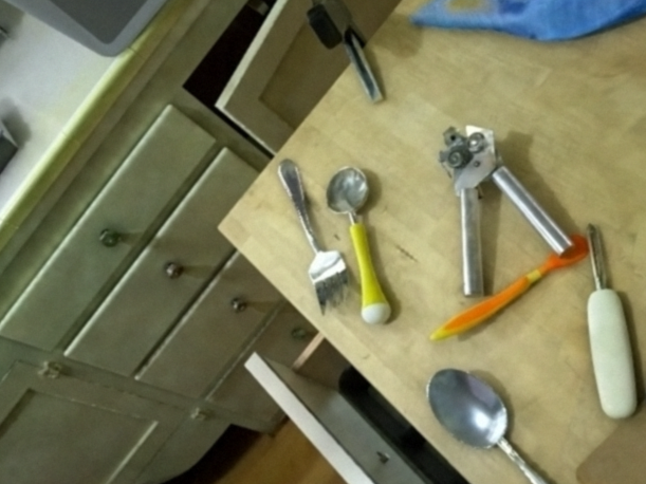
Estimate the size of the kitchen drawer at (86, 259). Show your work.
Physical span: about 45.8 cm
Endpoints: (23, 342), (193, 121)
Span in pixels = sqrt((193 - 23)^2 + (342 - 121)^2) = 279 px
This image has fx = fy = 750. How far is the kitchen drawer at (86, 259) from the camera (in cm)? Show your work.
Depth = focal length * physical span / span in pixels = 750 * 45.8 / 279 = 123.1 cm
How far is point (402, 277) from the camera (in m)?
0.742
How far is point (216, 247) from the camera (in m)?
1.384
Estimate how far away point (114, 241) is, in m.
1.207
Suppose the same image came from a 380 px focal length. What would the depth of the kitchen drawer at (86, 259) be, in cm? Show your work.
Depth = focal length * physical span / span in pixels = 380 * 45.8 / 279 = 62.4 cm
